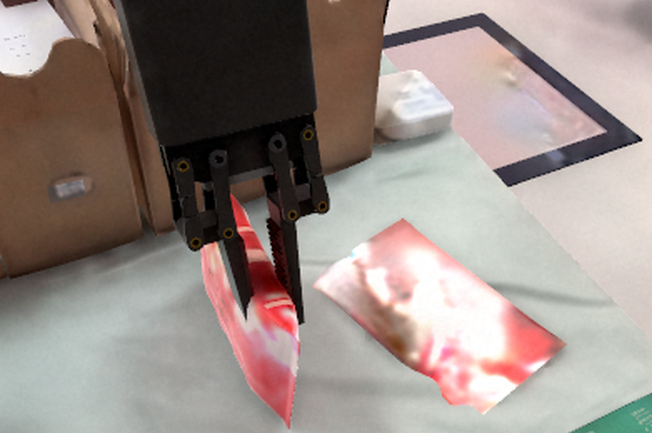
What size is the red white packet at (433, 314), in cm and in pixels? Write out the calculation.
Actual span: about 18.1 cm
Opposite edges: (352, 249), (520, 383)
Apparent span = sqrt((520 - 352)^2 + (383 - 249)^2) = 215 px
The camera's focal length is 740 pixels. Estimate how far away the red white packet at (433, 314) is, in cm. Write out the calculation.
Distance = focal length * actual span / apparent span = 740 * 18.1 / 215 = 62.3 cm
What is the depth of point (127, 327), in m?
0.566
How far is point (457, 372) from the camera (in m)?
0.551
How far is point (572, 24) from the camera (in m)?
2.009
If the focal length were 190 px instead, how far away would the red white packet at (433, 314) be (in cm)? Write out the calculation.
Distance = focal length * actual span / apparent span = 190 * 18.1 / 215 = 16.0 cm
